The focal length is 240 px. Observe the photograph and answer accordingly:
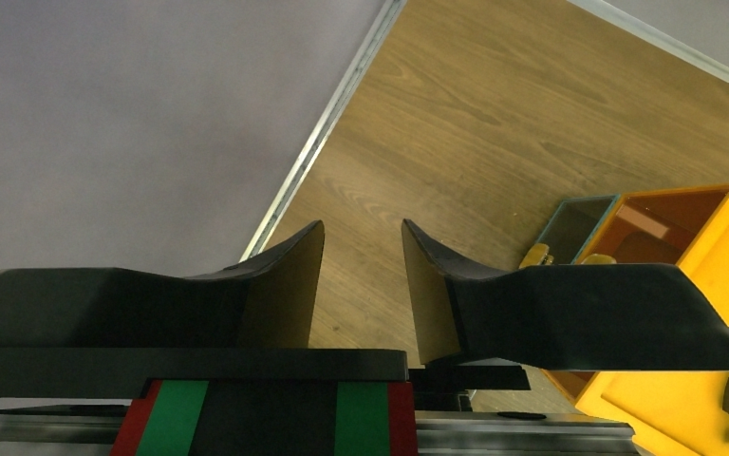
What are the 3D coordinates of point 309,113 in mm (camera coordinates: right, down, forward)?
(-80, -167, 350)

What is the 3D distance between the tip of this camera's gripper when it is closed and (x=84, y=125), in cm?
17.7

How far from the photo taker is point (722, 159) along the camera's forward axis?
0.856 feet

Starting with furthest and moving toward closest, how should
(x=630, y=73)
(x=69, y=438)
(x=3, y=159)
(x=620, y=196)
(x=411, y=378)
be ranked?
(x=630, y=73) → (x=620, y=196) → (x=3, y=159) → (x=411, y=378) → (x=69, y=438)

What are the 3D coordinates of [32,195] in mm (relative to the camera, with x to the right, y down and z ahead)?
(-198, -20, 143)

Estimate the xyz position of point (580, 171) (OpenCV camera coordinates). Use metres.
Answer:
(0.252, -0.066, 0.279)

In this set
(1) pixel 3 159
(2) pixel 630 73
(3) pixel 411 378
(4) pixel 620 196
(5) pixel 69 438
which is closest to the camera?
(5) pixel 69 438

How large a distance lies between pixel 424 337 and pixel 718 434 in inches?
8.52

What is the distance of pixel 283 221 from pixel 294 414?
1.062 feet

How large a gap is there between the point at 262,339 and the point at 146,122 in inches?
7.70

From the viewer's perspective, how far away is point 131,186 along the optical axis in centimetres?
18.9

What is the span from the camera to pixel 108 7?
127 millimetres

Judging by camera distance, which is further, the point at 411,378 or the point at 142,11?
the point at 142,11

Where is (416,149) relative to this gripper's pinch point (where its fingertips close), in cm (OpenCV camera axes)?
(6.7, -9.1, 16.0)

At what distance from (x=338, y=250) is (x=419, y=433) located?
0.974 feet

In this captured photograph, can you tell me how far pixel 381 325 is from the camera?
0.321m

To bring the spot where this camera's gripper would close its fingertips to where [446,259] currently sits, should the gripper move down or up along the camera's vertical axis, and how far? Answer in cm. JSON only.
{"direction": "down", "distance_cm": 1.9}

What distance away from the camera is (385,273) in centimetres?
31.6

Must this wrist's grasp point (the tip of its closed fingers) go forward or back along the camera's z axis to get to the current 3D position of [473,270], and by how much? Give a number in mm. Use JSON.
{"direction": "back", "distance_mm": 73}

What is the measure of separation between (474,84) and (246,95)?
25.8 centimetres

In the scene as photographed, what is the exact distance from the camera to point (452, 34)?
0.289m

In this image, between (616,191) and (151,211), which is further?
(616,191)

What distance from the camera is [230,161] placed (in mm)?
266

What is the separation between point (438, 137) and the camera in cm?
29.8

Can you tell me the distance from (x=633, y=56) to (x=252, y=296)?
44.0 cm

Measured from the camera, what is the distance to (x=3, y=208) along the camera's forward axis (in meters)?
0.135

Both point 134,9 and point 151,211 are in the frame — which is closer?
point 134,9
